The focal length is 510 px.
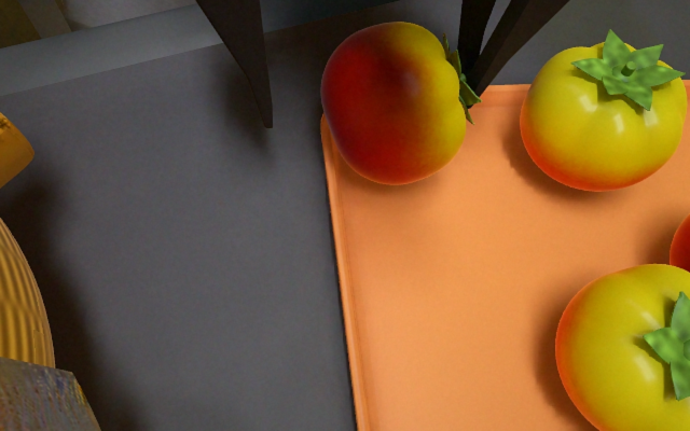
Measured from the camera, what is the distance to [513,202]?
25.9 cm

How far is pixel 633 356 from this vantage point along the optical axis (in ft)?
0.582

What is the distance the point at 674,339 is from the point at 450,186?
11.8cm

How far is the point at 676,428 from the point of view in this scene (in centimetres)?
17.2

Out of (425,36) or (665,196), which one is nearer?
(425,36)

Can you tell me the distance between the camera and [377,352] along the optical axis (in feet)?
0.730

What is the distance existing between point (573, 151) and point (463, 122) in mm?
54

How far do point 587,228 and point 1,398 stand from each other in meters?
0.248

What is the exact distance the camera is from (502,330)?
23.2 cm

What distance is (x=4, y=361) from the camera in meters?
0.126

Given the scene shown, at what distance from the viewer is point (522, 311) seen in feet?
0.776

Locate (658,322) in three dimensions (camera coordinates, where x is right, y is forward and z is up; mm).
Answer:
(111, 179, -38)

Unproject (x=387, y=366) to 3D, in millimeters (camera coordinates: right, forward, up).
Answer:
(18, 221, -66)

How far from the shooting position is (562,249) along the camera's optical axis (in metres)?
0.251

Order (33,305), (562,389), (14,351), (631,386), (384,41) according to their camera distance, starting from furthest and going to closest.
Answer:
(562,389)
(384,41)
(631,386)
(33,305)
(14,351)

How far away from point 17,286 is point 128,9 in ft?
2.101

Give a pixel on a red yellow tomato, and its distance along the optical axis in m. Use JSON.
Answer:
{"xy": [412, 115], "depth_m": 0.199}

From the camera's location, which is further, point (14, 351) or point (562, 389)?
point (562, 389)
